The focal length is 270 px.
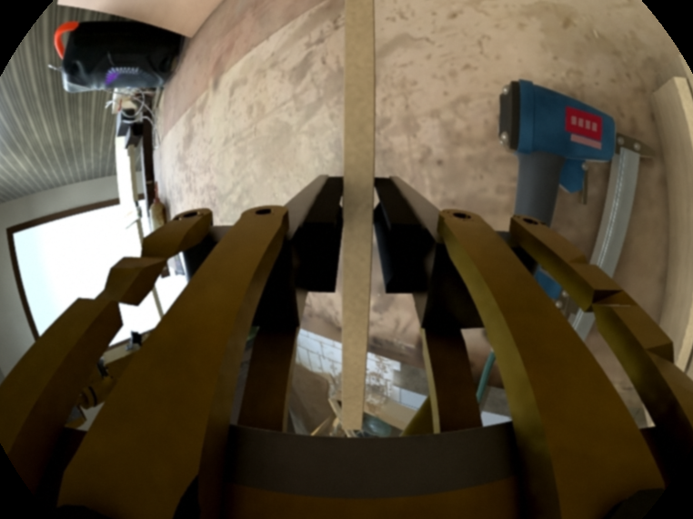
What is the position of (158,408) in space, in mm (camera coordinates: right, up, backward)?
(-13, -10, -14)

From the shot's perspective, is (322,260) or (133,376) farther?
(322,260)

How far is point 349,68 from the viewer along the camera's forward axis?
0.099 m

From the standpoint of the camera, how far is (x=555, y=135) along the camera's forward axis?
0.444ft

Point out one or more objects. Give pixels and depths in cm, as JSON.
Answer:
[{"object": "beige wooden strip", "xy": [358, 153], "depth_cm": 11.1}, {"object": "blue pneumatic nailer", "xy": [554, 118], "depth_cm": 13.1}]

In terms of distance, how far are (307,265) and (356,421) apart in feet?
0.456

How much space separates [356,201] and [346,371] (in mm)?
93

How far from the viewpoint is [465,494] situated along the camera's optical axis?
12mm

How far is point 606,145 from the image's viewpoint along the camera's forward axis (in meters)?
0.119

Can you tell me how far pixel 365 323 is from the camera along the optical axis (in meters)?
0.135

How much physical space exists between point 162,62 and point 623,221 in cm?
101.0

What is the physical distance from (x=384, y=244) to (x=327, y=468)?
0.257 ft

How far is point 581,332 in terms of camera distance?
0.563 ft

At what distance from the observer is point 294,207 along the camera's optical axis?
7.3cm

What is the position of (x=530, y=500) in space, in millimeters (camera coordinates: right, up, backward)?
(12, -16, -10)

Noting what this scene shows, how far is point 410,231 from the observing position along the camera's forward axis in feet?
0.211

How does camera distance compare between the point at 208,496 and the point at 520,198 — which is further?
the point at 520,198

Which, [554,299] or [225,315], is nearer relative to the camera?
[225,315]
